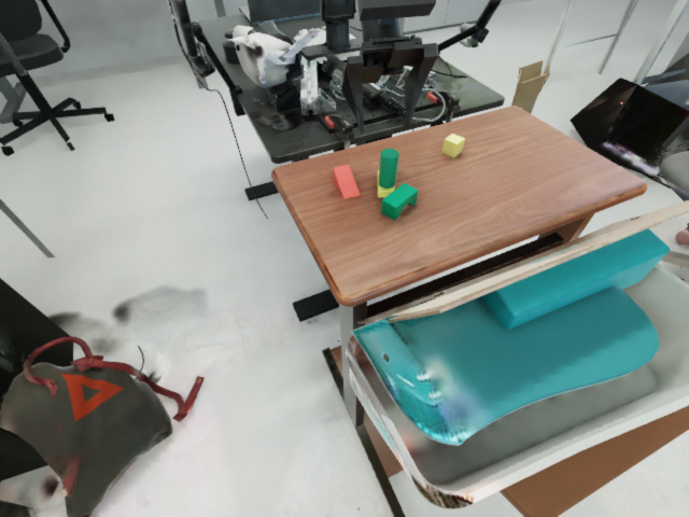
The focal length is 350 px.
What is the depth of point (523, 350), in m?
0.421
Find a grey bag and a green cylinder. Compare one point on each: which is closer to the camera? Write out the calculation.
Grey bag: pixel (86, 405), depth ~ 86.6 cm
Green cylinder: pixel (390, 167), depth ~ 57.3 cm
Comparison: 57.3 < 86.6
Closer to the camera: green cylinder
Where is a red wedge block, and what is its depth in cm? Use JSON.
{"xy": [347, 177], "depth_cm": 62.7}
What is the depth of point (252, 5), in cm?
120.8
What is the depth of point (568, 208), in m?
0.587
